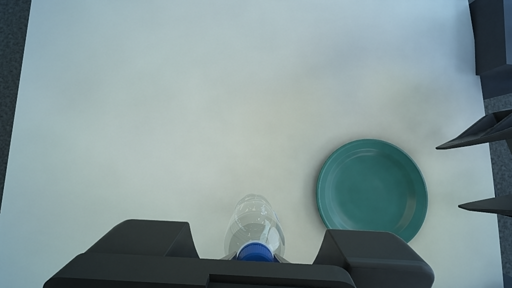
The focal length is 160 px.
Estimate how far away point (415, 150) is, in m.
0.268
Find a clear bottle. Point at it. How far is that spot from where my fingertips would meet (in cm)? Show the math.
Where the fingertips would meet: at (253, 256), depth ~ 13.5 cm
Clear bottle: at (259, 218), depth ~ 15.3 cm
Ahead = object depth - fingertip depth = 15.3 - 13.5 = 1.8 cm
Right of the fingertips ~ 0.5 cm
Down from the fingertips ~ -2.4 cm
Total distance = sqrt(ahead**2 + right**2 + down**2) = sqrt(1.8**2 + 0.5**2 + (-2.4)**2) = 3.0 cm
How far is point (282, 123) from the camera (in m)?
0.268
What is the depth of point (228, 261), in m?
0.033
